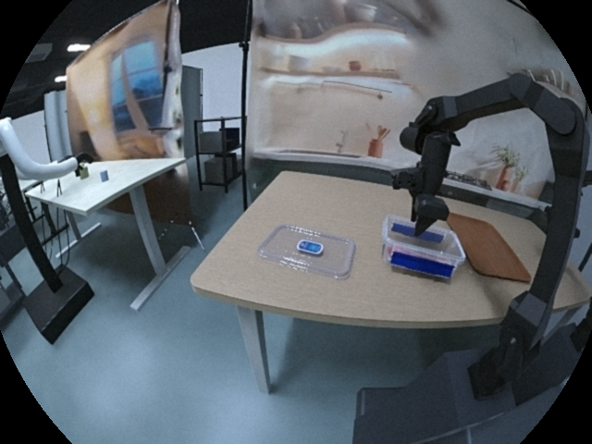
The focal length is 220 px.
depth check: point (308, 197) vs the clear lid at (283, 239), which is farther
[A] point (308, 197)
[B] the clear lid at (283, 239)
Answer: A
depth check: point (143, 151) vs the clear plastic food container at (441, 249), which is farther
[A] point (143, 151)
[B] the clear plastic food container at (441, 249)
Answer: A
depth check: point (387, 366) vs the brown wooden tray at (493, 259), which is farther
[A] point (387, 366)
[B] the brown wooden tray at (493, 259)
Answer: A
depth check: point (423, 174) vs point (170, 110), which is farther
[A] point (423, 174)
[B] point (170, 110)
Answer: B
depth check: point (363, 269) vs point (321, 344), which is farther
[A] point (363, 269)
[B] point (321, 344)
Answer: B
What is the Euclidean distance between point (321, 344) and point (170, 110)?
[A] 91.9 centimetres
[B] 176.2 centimetres
Answer: B
Between point (423, 174) and the brown wooden tray at (493, 259), how far is it?
[A] 43.1 centimetres
[B] 4.8 centimetres
[C] 20.7 centimetres
[D] 9.9 centimetres
Answer: A
